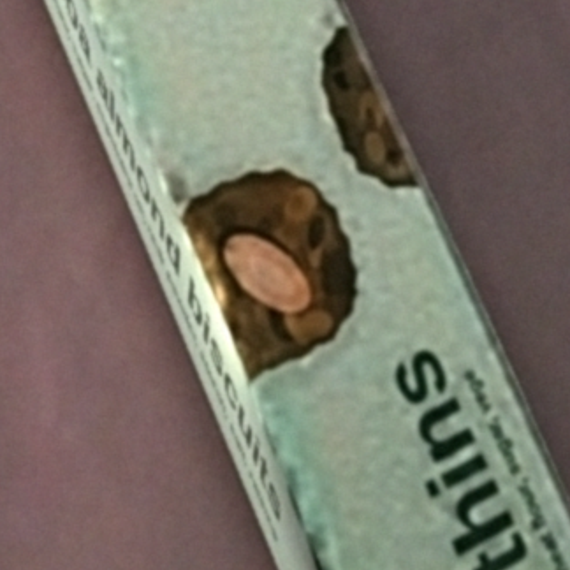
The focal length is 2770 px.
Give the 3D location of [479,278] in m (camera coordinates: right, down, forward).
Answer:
(0.037, -0.001, 0.521)

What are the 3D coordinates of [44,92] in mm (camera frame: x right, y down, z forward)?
(-46, -37, 533)

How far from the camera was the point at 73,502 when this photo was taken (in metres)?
0.499

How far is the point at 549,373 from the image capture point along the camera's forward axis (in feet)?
1.683

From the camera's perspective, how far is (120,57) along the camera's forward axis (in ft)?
1.609

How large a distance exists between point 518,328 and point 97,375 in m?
0.079

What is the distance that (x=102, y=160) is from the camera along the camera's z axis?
0.527 metres

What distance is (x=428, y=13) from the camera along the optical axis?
21.43 inches

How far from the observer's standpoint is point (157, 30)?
0.493 m

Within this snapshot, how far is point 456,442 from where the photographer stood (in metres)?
0.463

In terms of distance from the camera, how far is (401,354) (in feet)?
1.538

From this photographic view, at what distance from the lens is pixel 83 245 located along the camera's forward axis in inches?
20.43

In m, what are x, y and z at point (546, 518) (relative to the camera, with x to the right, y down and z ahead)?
(0.043, 0.038, 0.458)
